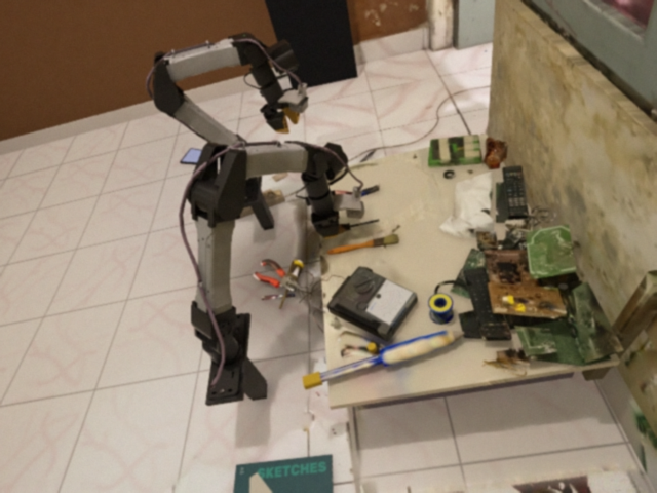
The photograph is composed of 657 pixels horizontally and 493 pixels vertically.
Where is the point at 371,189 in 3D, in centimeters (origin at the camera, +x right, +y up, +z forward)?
(12.2, 16.4, 120.1)

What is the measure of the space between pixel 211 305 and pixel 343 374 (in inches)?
11.50

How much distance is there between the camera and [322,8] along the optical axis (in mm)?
1788

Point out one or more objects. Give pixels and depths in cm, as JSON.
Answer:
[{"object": "analog multimeter", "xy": [351, 300], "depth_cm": 93.1}, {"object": "solder wire spool", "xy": [441, 314], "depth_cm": 86.1}, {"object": "light green circuit board", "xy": [550, 249], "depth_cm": 83.4}, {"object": "green box", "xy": [453, 155], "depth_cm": 119.5}, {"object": "orange handled pliers", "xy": [285, 282], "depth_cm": 124.8}]

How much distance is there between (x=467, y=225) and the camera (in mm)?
997

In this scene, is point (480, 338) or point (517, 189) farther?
point (517, 189)

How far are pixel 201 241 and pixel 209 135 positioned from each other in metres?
0.52

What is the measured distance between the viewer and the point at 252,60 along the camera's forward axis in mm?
1082

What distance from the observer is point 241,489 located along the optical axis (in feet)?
3.03

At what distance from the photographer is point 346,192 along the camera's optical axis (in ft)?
3.99

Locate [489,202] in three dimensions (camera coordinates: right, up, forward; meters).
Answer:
(0.403, 0.109, 1.049)

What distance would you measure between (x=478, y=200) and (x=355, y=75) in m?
1.20

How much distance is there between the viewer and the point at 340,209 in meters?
1.01

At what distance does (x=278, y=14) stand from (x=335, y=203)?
1.20m

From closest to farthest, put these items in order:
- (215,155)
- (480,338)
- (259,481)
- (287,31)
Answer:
1. (215,155)
2. (480,338)
3. (259,481)
4. (287,31)

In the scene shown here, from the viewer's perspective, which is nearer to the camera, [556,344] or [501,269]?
[556,344]

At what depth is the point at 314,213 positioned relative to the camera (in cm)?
103.1

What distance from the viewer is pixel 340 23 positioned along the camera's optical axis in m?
1.83
